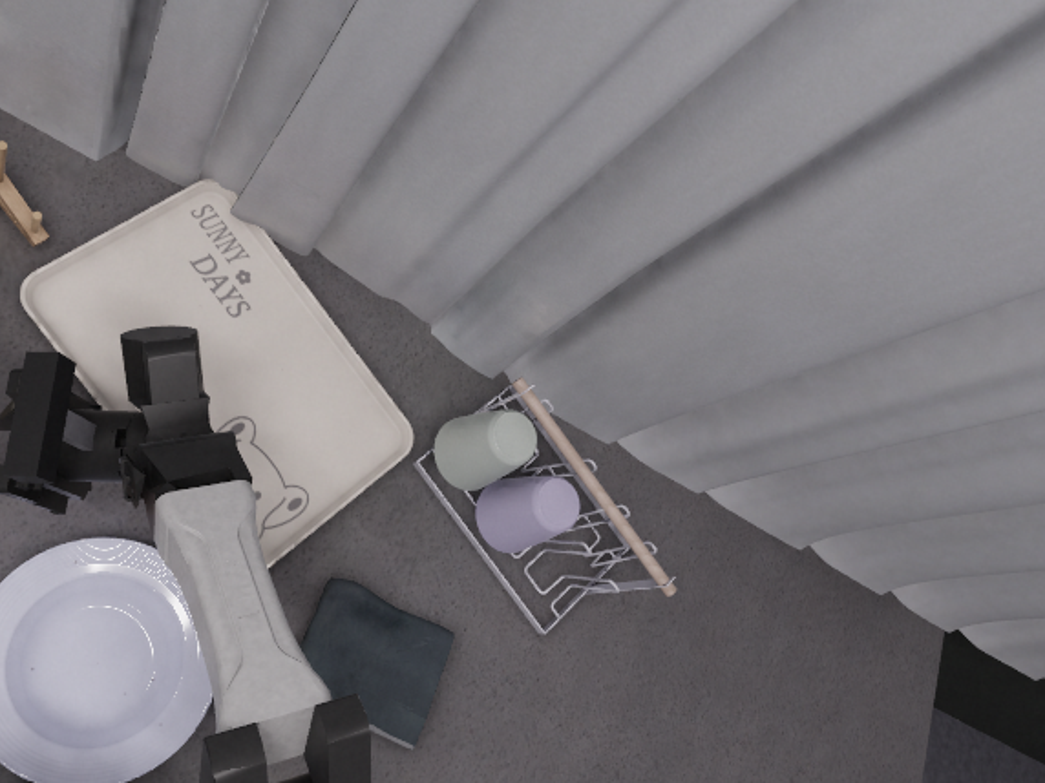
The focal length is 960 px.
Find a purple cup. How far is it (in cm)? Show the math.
Location: (552, 506)
Edge pixels: (527, 476), (527, 548)
Span in the image = 548 − 476 = 72 px
Real span ≈ 8.2 cm
Depth = focal length × real span ÷ span in the image = 960 × 8.2 ÷ 72 = 109.3 cm
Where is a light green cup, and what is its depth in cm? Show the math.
Location: (492, 448)
Edge pixels: (469, 414), (501, 477)
Span in the image = √((501 − 469)² + (477 − 414)²) = 71 px
Real span ≈ 7.8 cm
Depth = focal length × real span ÷ span in the image = 960 × 7.8 ÷ 71 = 105.5 cm
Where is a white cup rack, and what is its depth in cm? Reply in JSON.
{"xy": [556, 438], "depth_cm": 100.0}
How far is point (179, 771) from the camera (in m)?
0.926
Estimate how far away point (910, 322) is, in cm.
81.0
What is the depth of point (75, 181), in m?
1.019
